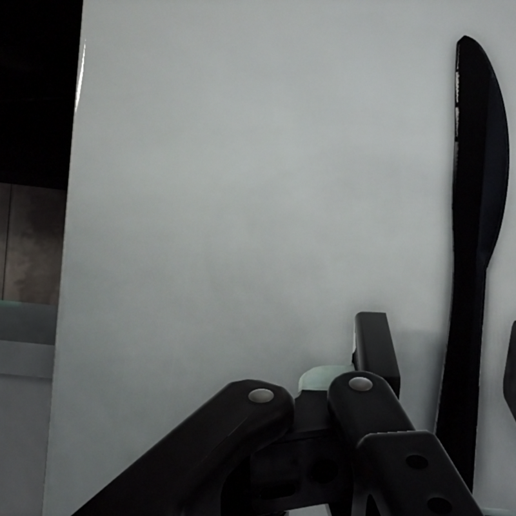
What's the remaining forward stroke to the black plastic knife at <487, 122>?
31 mm.
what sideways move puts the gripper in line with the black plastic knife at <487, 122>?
Right 14 mm.
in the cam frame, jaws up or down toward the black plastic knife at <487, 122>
Up.
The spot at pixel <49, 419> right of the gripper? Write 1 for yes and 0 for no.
0
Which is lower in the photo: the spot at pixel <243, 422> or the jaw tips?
The spot at pixel <243, 422>.
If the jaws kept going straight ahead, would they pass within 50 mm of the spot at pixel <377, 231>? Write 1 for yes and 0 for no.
1
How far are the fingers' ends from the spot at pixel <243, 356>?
58 mm.
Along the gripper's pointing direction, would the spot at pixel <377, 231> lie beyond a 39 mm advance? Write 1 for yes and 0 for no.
0
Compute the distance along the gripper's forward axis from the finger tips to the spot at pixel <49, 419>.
11 mm.
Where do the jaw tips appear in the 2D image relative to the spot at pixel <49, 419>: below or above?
Above.
